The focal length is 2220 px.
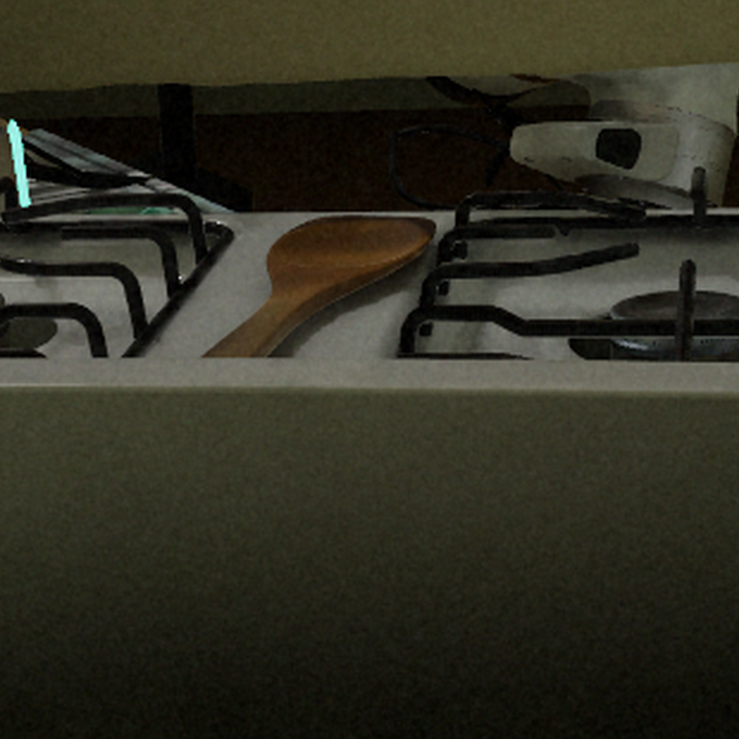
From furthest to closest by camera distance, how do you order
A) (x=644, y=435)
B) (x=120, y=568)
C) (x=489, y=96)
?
(x=489, y=96) → (x=120, y=568) → (x=644, y=435)

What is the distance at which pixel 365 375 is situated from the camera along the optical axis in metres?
0.534

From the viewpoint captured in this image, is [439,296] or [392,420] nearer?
[392,420]

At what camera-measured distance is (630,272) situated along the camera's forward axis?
1051mm

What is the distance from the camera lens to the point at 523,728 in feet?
1.788

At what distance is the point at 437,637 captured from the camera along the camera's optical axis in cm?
54.1

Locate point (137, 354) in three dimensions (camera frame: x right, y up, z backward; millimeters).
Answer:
(-94, 6, -896)

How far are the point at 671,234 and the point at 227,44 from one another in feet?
1.990

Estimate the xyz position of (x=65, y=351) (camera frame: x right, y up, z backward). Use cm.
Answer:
(-13.5, 0.8, -98.5)

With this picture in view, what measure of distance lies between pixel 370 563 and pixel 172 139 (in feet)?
4.812

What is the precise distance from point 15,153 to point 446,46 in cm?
122.4

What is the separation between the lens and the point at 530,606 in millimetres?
534

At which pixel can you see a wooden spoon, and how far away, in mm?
(320, 253), 1007 mm

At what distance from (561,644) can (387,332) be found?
1.257 ft

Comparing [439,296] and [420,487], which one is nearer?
[420,487]

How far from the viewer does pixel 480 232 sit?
95.1 centimetres

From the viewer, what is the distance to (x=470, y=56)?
0.470m

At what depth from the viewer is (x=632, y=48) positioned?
0.466 metres
